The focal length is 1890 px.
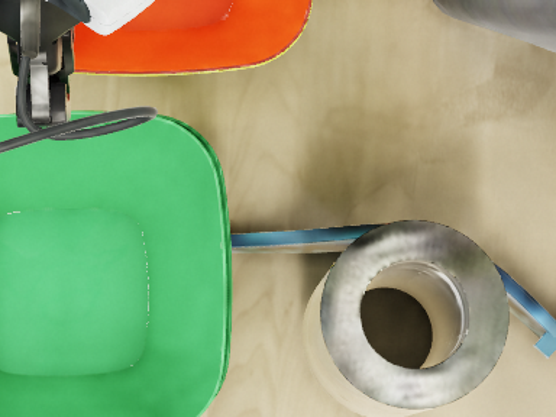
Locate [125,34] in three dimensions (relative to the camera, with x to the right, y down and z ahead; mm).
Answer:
(-99, -113, 1220)

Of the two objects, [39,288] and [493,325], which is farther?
[39,288]

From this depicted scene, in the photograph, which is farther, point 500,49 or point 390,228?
point 500,49

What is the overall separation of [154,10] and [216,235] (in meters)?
0.185

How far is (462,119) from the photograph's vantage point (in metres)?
1.243

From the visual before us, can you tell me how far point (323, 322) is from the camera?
1.064m

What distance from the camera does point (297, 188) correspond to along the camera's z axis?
1230 mm

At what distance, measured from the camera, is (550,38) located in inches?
41.15

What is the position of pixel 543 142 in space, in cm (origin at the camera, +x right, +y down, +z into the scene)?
(17.5, -4.3, 124.4)

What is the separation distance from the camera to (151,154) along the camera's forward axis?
115.2 centimetres

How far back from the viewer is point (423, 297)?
1.198 meters

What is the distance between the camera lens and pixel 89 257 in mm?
1184

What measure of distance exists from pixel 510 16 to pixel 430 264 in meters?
0.147

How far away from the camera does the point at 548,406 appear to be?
1.219 metres

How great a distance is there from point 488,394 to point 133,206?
0.259 metres

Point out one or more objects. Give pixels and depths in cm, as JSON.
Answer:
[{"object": "silver metal cylinder", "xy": [339, 367], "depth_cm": 106.1}]

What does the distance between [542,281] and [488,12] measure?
21.2cm

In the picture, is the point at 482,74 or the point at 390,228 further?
the point at 482,74
